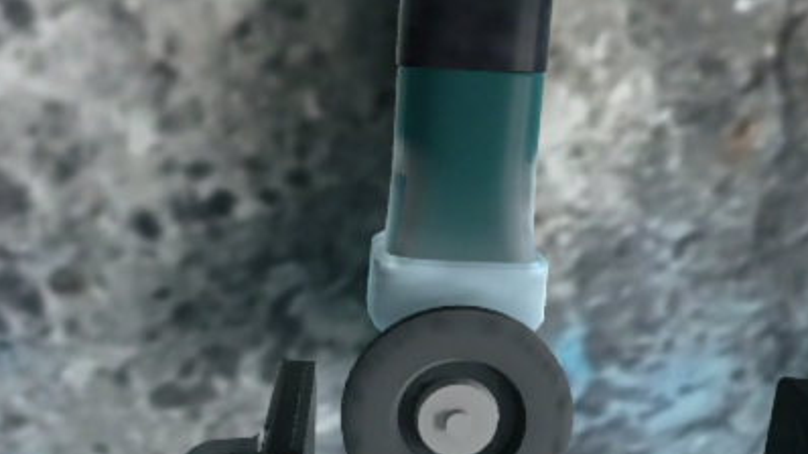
[INFO] left-right and up-down from the gripper axis to the surface at (539, 424) (cm; count right and up as positive): 2, -7
[INFO] the surface at (461, 232) depth along approach from fingertips (cm): 12
[INFO] the surface at (374, 250) left/right from fingers (cm; positive means right): -3
